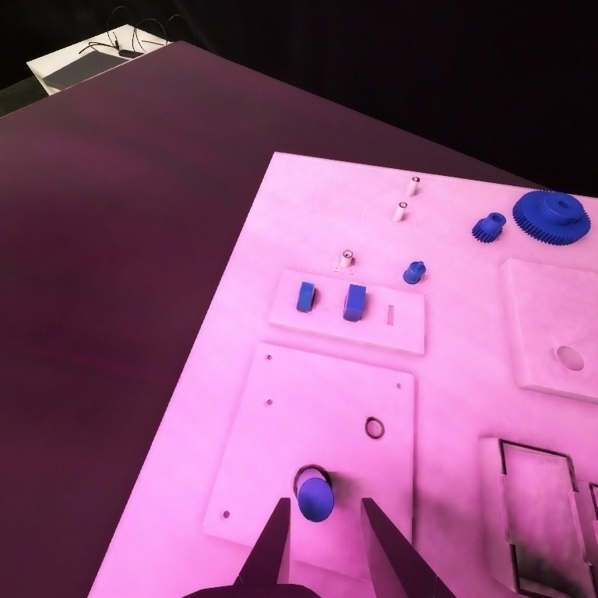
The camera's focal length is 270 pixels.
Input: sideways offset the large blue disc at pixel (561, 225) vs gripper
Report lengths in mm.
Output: right by 228 millimeters
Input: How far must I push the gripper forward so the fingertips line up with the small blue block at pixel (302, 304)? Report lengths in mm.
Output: 103 millimeters
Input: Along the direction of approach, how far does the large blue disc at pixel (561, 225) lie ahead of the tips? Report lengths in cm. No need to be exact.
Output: 15 centimeters
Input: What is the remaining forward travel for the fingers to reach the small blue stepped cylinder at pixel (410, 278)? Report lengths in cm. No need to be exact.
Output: 13 centimeters
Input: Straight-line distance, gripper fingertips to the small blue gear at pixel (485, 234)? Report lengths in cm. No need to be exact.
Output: 25 centimeters
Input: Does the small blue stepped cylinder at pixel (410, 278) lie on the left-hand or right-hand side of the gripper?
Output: right
